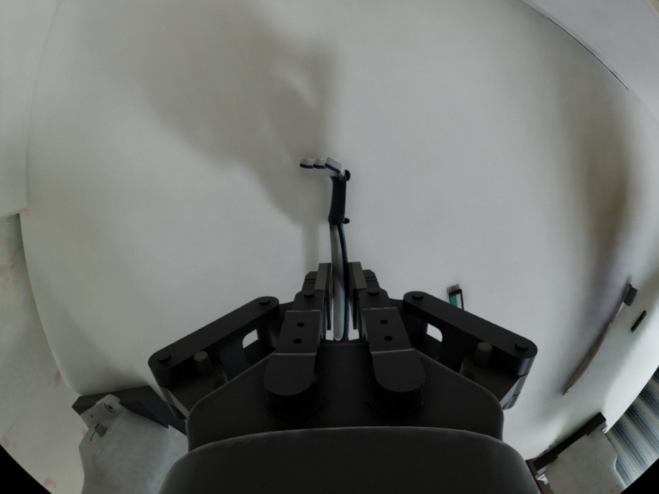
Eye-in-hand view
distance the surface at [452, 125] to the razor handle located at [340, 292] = 131 millimeters
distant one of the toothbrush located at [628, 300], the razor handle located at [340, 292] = the toothbrush
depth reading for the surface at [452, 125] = 165 millimeters
